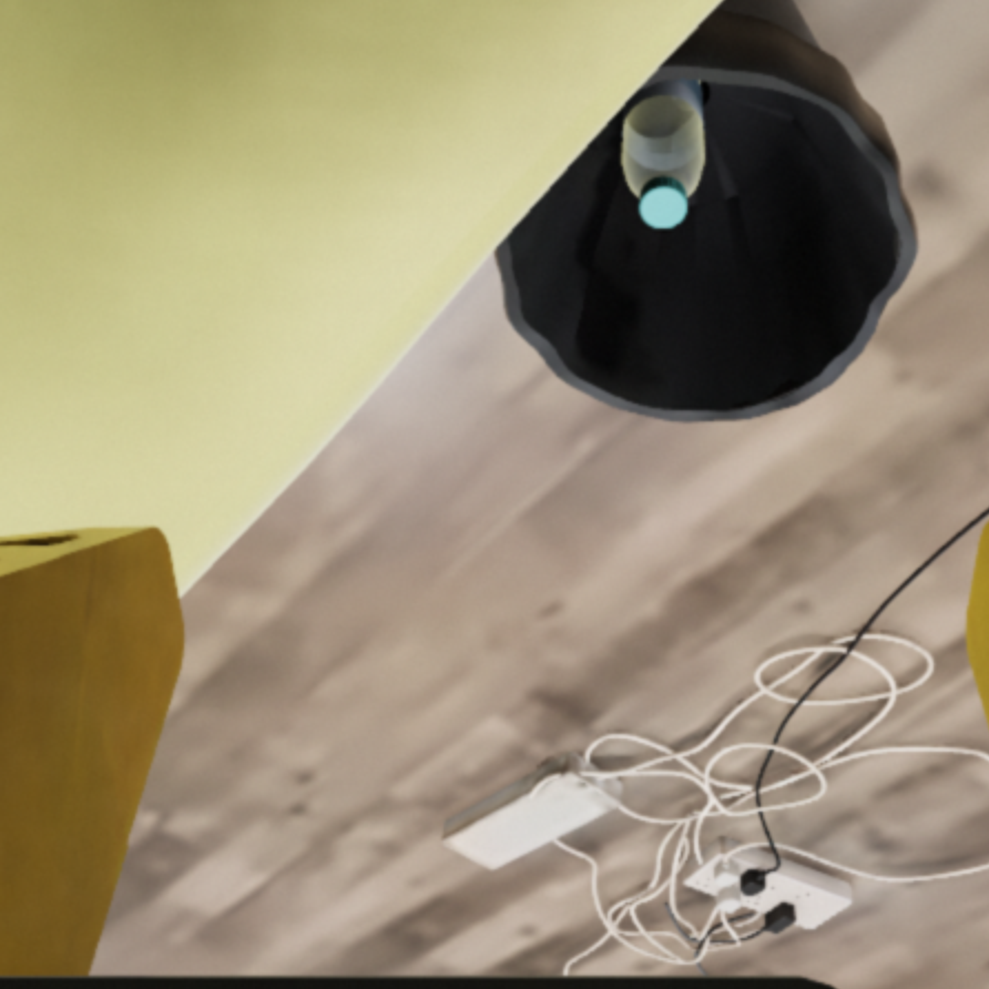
Before grasping pixel (353, 109), does the gripper need to go left?
Yes
How far does the hand need to go straight ahead to be even with pixel (353, 109), in centimeters?
Approximately 11.5 centimeters.
